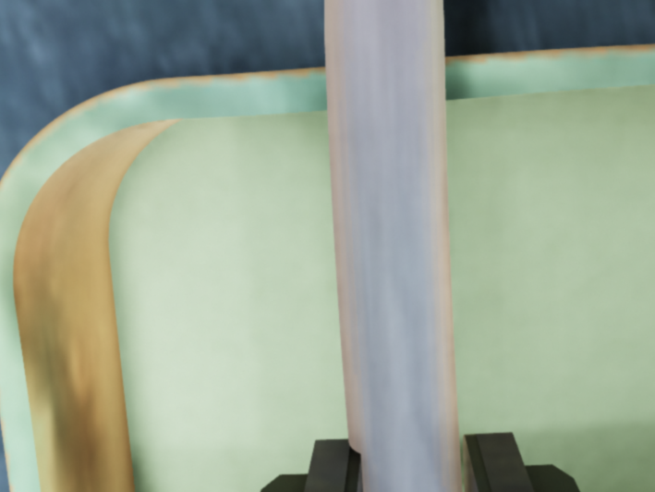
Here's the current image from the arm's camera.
Q1. If you stretched a string from point (x=509, y=375) straight to the wooden stick at (x=391, y=369), how long would it be in centimetres? Answer in JSON.
A1. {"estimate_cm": 8.5}

Q2. How far away does point (x=387, y=471) sit from the point where this was shot in centimetres? Answer in JSON.
A2. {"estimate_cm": 14.5}

Q3. Is the wooden stick at (x=391, y=369) less than 9 centimetres away from where the picture was taken? Answer in JSON.
A3. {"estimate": false}

Q4. In this picture, how far from the camera is point (x=172, y=469) in centimetres? Answer in JSON.
A4. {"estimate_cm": 22.9}

Q5. how far point (x=194, y=261) from point (x=625, y=34)
In centimetres, please. Answer in JSON.
A5. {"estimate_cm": 9.4}

Q6. Given 30 centimetres, is point (x=194, y=261) nearer the camera than that? Answer in JSON.
A6. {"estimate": true}

